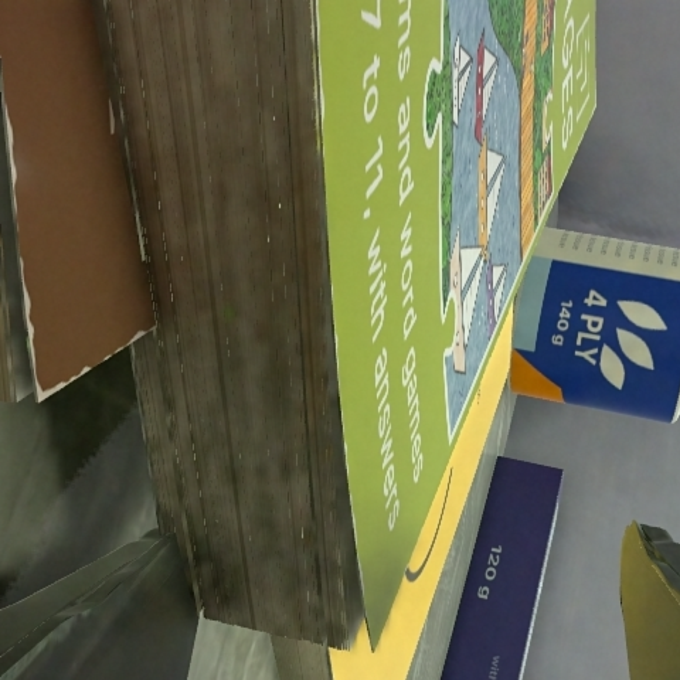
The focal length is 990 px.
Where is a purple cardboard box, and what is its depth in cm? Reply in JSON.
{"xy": [488, 616], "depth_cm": 56.8}
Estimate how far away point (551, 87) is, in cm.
22.4
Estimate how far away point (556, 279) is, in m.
0.566
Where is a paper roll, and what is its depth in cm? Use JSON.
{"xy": [642, 329], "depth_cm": 55.3}
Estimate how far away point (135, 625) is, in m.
0.116
